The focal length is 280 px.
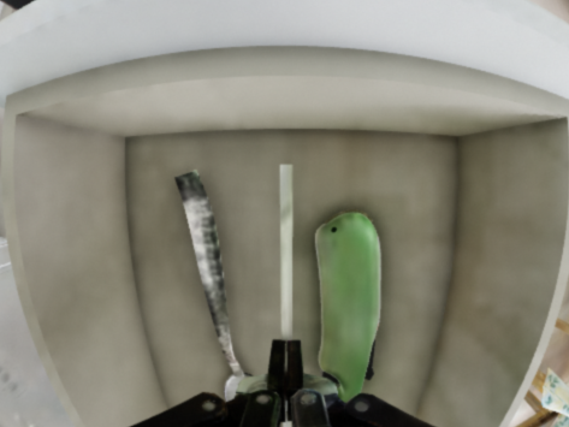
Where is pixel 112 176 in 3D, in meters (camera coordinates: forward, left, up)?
(0.156, 0.111, 0.022)

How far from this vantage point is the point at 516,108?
0.08 meters

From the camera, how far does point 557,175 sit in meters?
0.08

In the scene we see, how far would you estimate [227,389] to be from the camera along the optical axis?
0.19 m

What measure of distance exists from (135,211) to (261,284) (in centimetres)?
10.1

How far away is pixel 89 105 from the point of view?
0.08 m

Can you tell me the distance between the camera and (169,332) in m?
0.19

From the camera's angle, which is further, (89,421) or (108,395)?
(108,395)

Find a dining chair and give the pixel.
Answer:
(563, 326)

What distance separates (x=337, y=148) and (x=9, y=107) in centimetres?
18.1

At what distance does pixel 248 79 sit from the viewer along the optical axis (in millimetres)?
75

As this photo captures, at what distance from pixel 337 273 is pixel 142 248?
133 millimetres

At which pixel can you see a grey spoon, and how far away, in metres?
(200, 227), 0.151 metres

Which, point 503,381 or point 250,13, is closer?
point 250,13

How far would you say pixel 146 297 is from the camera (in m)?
0.18

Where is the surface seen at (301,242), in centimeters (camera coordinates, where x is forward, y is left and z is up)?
(17.8, -1.1, -1.9)

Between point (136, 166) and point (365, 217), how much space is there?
15.3cm

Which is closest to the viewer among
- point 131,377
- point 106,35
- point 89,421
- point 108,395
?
point 106,35

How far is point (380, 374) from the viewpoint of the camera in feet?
0.64
